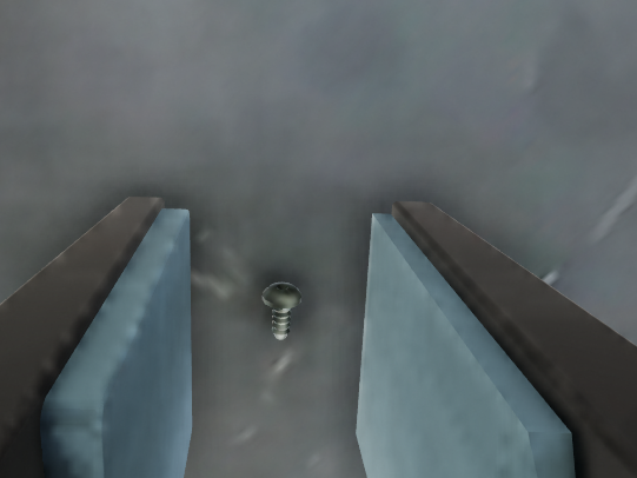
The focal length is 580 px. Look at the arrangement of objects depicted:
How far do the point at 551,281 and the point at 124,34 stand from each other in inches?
2.69

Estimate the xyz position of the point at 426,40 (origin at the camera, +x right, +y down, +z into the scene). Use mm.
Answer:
(13, -26, 76)

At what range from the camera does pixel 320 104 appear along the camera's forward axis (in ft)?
0.25

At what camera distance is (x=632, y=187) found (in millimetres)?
85

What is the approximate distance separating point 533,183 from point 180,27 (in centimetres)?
5.2

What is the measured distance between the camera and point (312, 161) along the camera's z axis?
80 millimetres

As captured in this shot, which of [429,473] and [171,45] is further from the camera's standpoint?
[171,45]

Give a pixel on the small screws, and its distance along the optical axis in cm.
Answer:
(290, 294), 8.1 cm

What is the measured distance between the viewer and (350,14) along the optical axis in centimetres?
7.4

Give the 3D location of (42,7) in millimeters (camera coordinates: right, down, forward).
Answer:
(-36, -30, 69)

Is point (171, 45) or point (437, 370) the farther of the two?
point (171, 45)

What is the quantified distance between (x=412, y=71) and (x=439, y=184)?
0.052 ft

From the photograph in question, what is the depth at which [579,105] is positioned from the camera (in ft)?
0.27

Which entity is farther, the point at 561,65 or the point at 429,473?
the point at 561,65

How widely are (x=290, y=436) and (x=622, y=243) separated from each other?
5.5cm

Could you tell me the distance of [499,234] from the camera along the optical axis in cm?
8.6

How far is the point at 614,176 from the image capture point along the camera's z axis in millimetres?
85

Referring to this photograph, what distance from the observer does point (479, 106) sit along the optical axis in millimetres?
80
